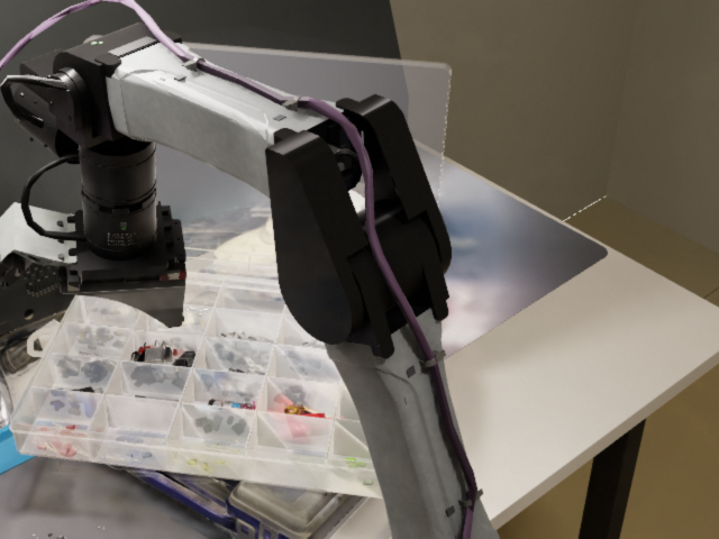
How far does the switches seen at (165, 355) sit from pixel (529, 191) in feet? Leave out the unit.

5.7

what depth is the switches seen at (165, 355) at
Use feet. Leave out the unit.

3.4

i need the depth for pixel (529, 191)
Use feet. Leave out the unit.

8.7

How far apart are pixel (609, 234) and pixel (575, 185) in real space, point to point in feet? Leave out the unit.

0.5

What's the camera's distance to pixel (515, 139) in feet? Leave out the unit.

8.3

